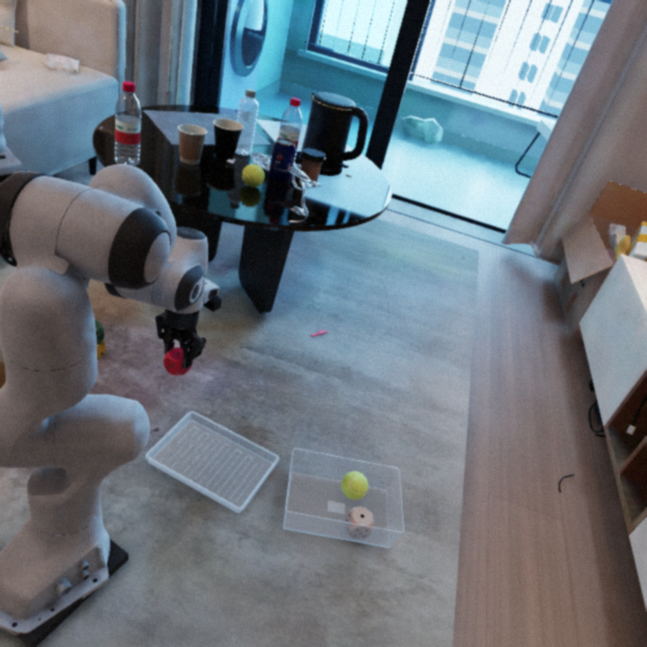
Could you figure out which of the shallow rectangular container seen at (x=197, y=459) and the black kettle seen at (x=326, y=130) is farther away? black kettle
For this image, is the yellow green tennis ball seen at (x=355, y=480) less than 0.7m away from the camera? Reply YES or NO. NO.
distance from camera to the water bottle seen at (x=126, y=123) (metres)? 1.41
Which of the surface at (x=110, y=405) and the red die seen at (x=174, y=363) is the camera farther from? red die seen at (x=174, y=363)
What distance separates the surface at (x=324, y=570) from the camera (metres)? 1.13
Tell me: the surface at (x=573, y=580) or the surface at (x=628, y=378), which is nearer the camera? surface at (x=573, y=580)
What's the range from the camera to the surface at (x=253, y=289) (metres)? 1.82
